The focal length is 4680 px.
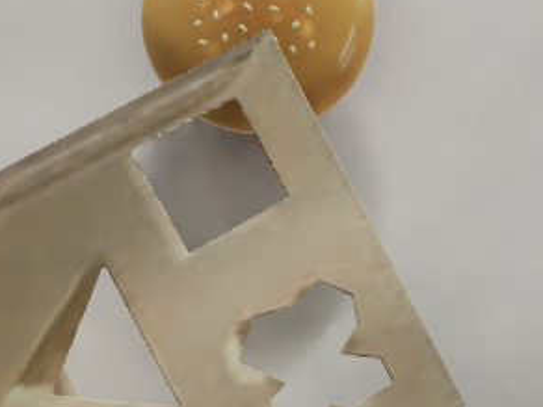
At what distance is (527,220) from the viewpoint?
1.448m

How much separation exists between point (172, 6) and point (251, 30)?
26 millimetres

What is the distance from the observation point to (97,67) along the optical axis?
145.4 cm

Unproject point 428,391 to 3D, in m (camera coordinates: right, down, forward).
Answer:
(0.044, 0.052, 1.307)

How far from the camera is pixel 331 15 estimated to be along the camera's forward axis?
1.407 m

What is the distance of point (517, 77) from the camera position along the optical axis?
1.454 metres

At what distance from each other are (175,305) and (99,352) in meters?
0.134

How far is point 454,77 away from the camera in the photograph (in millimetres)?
1454

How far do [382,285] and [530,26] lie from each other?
17.2cm

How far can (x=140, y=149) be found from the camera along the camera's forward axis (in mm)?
1450

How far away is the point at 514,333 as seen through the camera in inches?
56.78

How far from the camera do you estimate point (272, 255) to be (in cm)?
131.3

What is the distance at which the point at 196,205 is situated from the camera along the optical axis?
144.8 centimetres

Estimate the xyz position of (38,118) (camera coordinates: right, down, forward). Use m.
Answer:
(-0.072, -0.027, 1.452)

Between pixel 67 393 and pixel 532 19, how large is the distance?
23.1 centimetres

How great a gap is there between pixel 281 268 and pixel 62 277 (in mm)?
62

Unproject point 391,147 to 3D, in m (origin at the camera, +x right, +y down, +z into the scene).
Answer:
(0.037, -0.017, 1.451)
